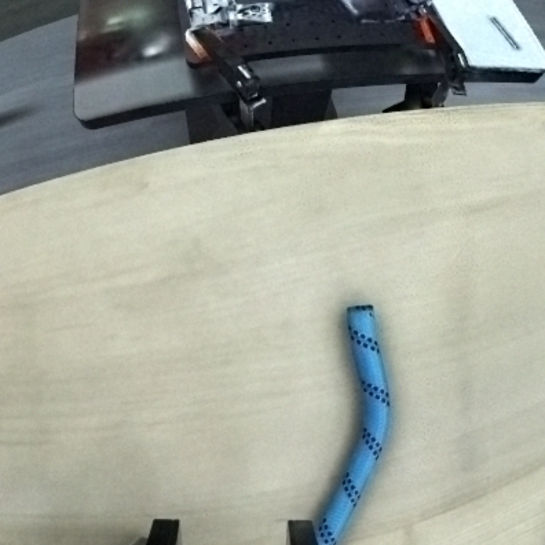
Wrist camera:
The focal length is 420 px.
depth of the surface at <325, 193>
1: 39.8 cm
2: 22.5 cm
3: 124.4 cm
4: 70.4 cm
2
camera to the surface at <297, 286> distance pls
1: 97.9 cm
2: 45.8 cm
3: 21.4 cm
3
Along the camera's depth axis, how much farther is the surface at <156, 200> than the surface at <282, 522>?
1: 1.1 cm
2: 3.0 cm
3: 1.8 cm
2
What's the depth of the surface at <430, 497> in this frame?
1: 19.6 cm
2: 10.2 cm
1
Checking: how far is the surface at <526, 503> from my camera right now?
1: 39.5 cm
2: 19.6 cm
2
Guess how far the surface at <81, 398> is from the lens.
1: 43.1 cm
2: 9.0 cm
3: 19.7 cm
3
